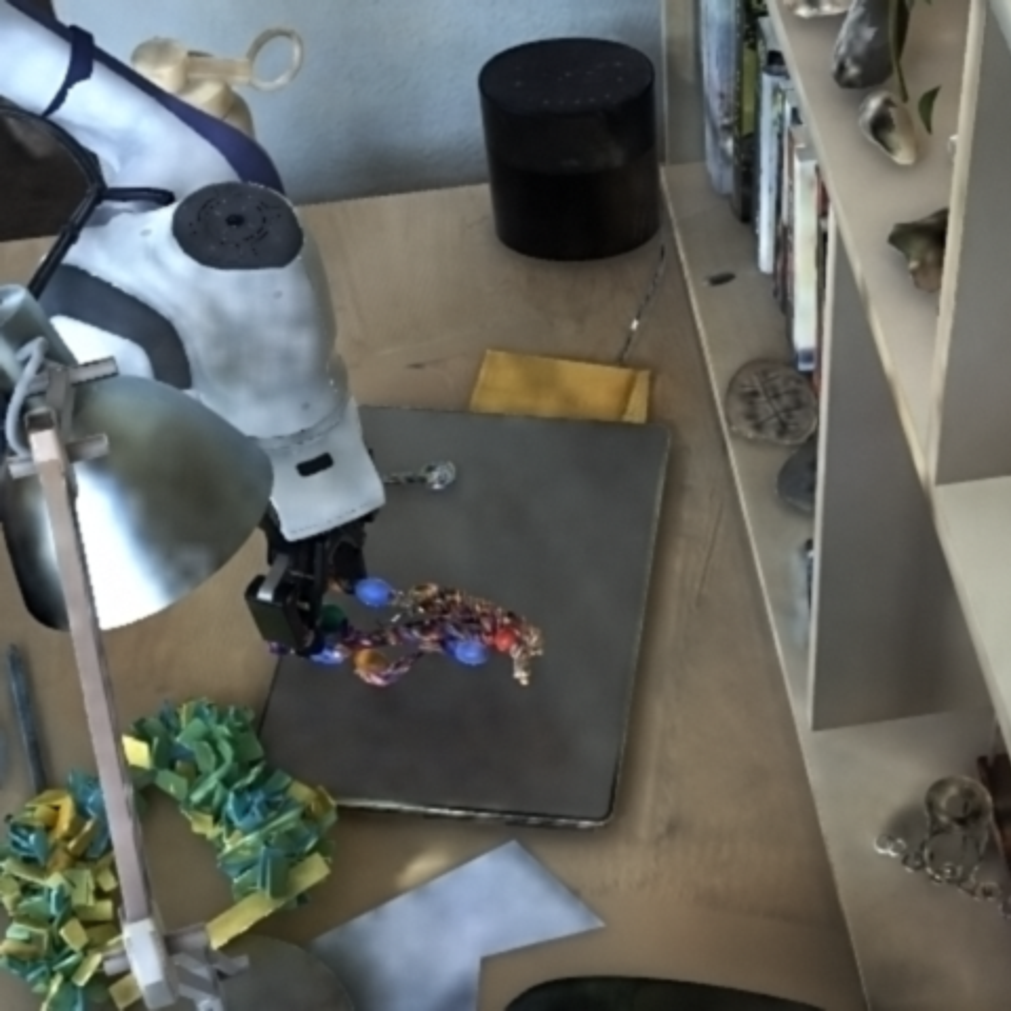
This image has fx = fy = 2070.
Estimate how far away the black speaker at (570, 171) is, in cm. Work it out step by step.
Physical span ≈ 18.0 cm
Edges: (565, 38), (574, 260)
Apparent span = √((574 - 565)² + (260 - 38)²) = 222 px
Distance = focal length × physical span / apparent span = 2070 × 18.0 / 222 = 167.8 cm
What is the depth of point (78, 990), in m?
1.251
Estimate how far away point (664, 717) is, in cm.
142.1
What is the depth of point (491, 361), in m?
1.641
